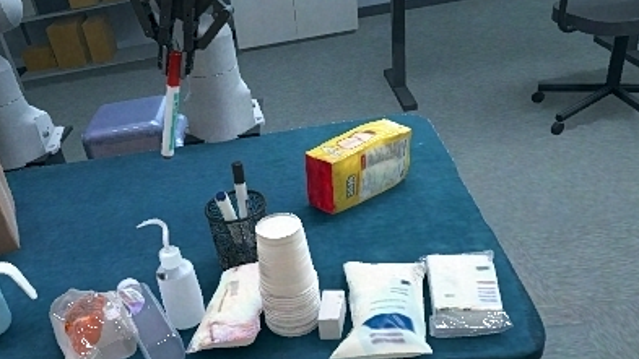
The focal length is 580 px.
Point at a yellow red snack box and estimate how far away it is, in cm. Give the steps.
Location: (369, 169)
Endpoints: (307, 189), (409, 140)
Size in the image = √((409 - 307)² + (189 - 140)²) = 113 px
Real size ≈ 18.5 cm
Depth = focal length · real size / size in the image = 580 · 18.5 / 113 = 95.0 cm
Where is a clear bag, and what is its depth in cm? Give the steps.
Location: (106, 324)
Endpoints: (59, 345), (126, 308)
Size in the image = √((126 - 59)² + (345 - 308)²) = 77 px
Real size ≈ 9.7 cm
Depth = focal length · real size / size in the image = 580 · 9.7 / 77 = 73.1 cm
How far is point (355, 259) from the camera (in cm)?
83.3
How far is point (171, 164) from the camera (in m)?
1.207
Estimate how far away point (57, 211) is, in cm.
112.2
